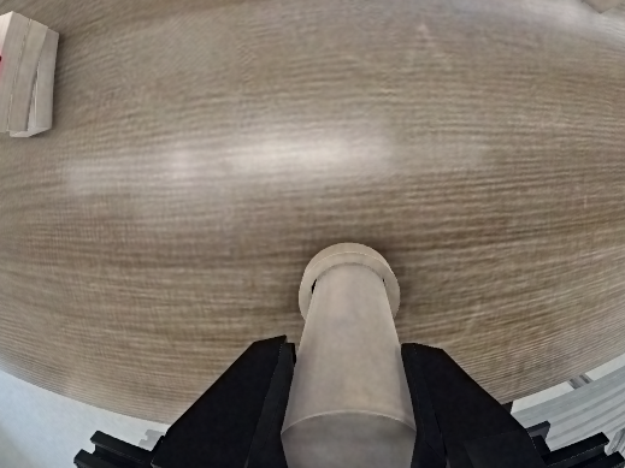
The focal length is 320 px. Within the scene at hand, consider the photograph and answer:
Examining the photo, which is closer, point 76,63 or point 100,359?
point 76,63

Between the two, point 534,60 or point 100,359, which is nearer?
point 534,60

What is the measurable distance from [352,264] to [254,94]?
3.24 inches

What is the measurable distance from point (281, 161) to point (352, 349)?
8.9 cm

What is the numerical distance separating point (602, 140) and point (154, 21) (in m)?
0.246

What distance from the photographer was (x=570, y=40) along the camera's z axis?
0.108 m

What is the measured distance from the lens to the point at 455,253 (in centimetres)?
13.7

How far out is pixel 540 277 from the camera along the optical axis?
0.450 ft

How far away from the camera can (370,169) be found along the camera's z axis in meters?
0.132

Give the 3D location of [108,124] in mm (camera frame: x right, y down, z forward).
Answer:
(-106, -51, 136)

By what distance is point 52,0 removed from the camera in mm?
122

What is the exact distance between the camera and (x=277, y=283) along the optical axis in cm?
14.6

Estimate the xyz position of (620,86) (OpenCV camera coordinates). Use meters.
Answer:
(0.177, -0.080, 0.110)

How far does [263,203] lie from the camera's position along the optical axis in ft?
0.454

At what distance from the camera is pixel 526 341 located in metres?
0.145

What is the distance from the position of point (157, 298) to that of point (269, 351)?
0.351 feet

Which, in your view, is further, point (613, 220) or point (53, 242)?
point (53, 242)
